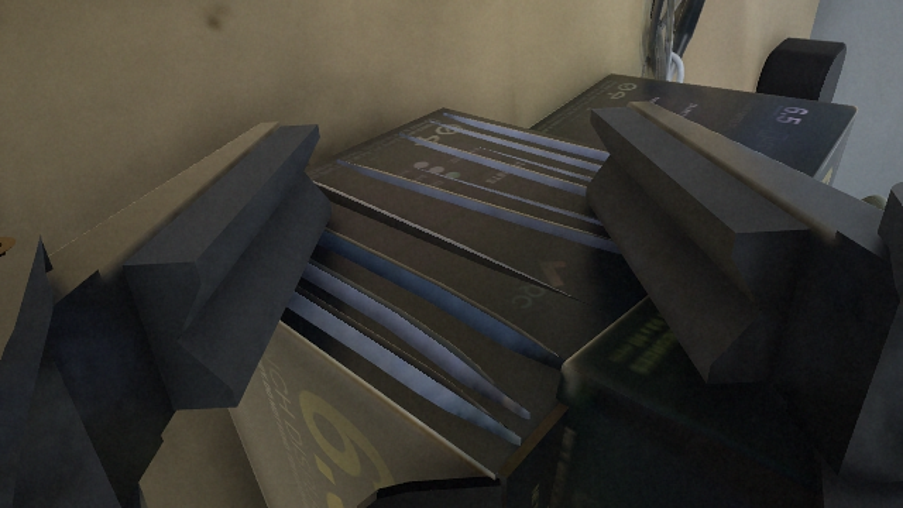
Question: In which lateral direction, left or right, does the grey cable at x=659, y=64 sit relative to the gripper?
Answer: right

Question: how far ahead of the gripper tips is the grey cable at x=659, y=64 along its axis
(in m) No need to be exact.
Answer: 0.16

